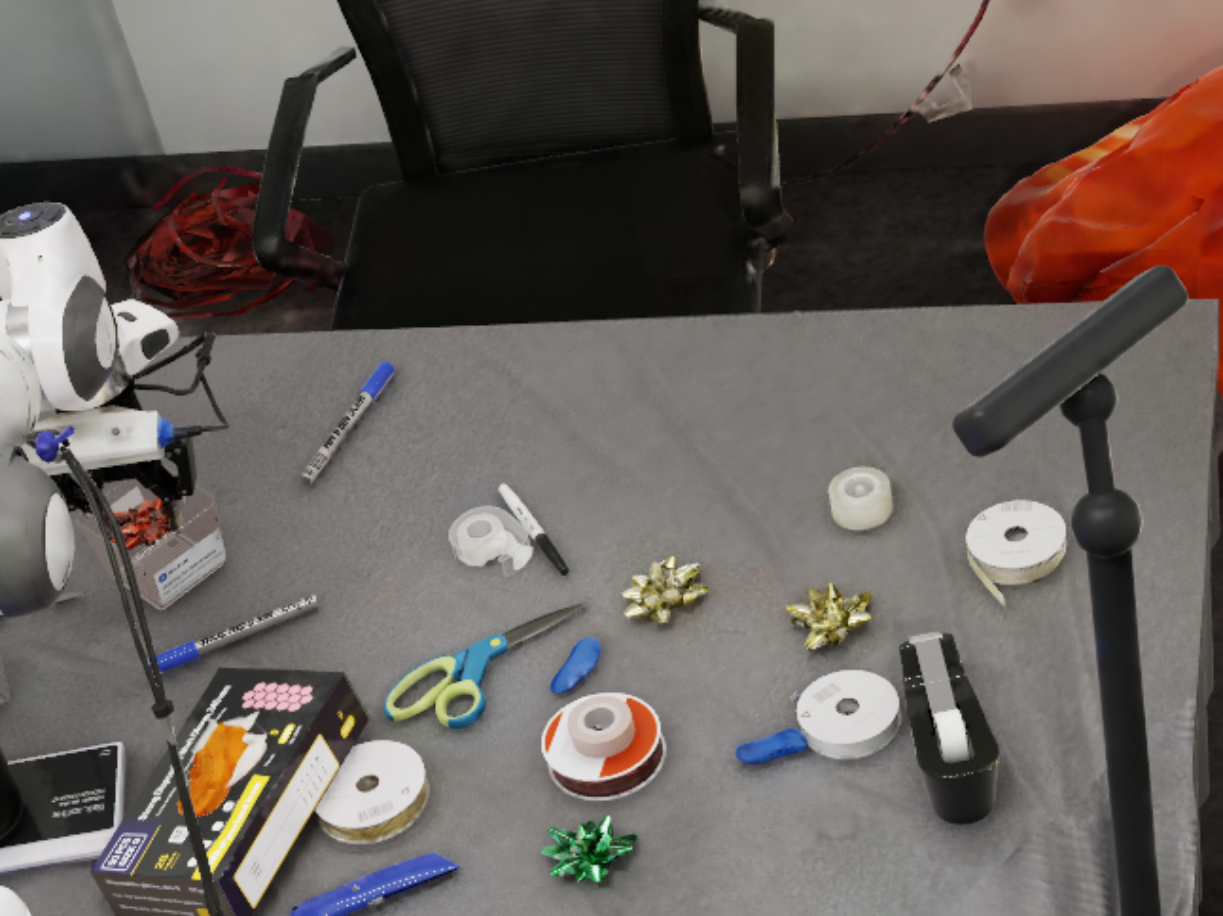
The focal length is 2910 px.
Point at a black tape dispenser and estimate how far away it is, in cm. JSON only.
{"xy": [949, 682], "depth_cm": 230.0}
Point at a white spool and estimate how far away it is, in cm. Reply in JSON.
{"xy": [1004, 551], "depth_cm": 243.5}
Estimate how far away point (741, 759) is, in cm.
236.0
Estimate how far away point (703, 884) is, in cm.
229.2
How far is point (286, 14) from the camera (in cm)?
409.9
